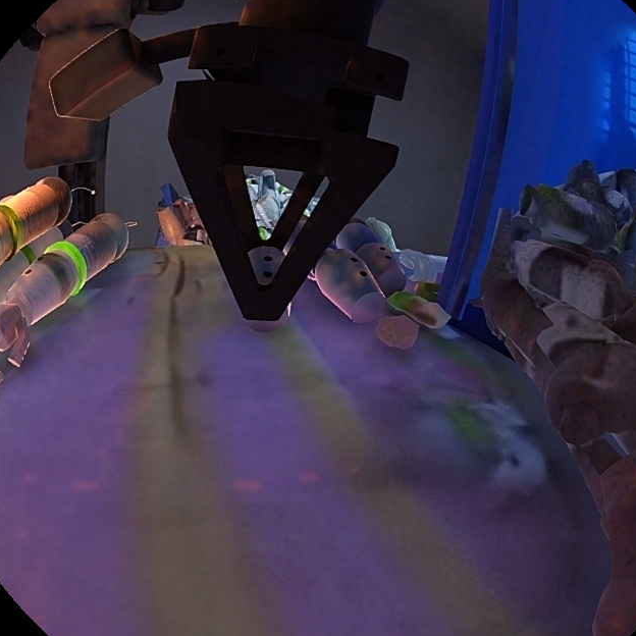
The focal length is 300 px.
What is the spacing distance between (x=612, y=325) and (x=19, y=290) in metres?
0.28

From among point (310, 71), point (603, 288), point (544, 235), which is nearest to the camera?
point (310, 71)

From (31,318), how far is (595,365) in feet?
0.79

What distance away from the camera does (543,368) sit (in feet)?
0.32

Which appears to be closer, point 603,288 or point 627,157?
point 603,288

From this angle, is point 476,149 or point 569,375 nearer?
point 569,375

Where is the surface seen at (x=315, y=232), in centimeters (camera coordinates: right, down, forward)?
(-0.1, -2.8, 9.4)

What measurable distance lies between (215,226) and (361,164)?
4.8 centimetres

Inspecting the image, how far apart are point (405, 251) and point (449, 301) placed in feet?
0.32

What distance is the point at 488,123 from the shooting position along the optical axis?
4.85 inches

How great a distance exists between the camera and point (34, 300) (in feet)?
0.31

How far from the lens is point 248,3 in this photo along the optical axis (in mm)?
67

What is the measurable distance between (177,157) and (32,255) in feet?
0.51

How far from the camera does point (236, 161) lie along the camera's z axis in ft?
0.25

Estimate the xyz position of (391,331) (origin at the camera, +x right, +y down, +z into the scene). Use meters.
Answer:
(0.034, 0.006, 0.132)

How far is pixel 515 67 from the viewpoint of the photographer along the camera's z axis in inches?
3.89

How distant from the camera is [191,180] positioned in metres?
0.07

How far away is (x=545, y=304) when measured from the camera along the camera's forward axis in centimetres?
11.9

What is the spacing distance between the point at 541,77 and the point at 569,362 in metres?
0.25

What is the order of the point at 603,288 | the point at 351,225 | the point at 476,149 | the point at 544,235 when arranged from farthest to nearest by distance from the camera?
1. the point at 351,225
2. the point at 544,235
3. the point at 476,149
4. the point at 603,288

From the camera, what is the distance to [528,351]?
95 mm

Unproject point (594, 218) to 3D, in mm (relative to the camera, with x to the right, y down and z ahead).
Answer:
(176, -66, 122)

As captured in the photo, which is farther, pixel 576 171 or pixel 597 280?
pixel 576 171
